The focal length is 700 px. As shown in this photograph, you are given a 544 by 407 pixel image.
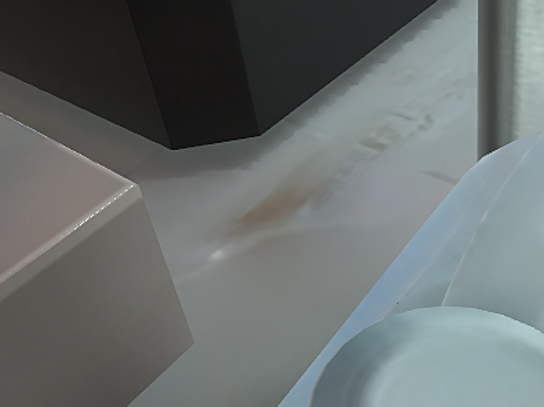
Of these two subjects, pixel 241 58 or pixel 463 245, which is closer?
pixel 463 245

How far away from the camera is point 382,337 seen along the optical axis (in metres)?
0.121

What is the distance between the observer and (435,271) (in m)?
0.171

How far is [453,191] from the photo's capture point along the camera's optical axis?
0.230m

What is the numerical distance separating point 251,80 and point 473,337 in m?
0.545

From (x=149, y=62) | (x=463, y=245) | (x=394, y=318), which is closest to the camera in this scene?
(x=394, y=318)

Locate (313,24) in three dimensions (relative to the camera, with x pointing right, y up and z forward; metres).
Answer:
(0.041, 0.178, 0.682)

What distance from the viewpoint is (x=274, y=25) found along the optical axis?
0.642 m

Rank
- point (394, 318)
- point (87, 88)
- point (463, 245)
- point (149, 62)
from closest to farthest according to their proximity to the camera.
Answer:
point (394, 318), point (463, 245), point (149, 62), point (87, 88)

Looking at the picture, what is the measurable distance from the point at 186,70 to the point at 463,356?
546mm

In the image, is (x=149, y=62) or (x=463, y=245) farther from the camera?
(x=149, y=62)

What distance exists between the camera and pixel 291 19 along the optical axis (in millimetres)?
656

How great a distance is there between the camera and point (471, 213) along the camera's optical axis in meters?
0.193

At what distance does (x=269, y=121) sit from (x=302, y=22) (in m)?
0.101

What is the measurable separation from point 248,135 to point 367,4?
20.0 cm

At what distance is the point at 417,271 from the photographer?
0.182 m

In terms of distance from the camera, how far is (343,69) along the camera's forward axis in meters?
0.746

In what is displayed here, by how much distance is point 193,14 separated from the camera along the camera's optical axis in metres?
0.597

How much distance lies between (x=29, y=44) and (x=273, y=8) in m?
0.313

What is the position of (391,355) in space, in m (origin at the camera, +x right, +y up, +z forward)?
(0.020, -0.025, 0.119)

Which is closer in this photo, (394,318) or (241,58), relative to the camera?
(394,318)

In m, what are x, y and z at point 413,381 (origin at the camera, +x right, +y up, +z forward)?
(0.023, -0.028, 0.115)
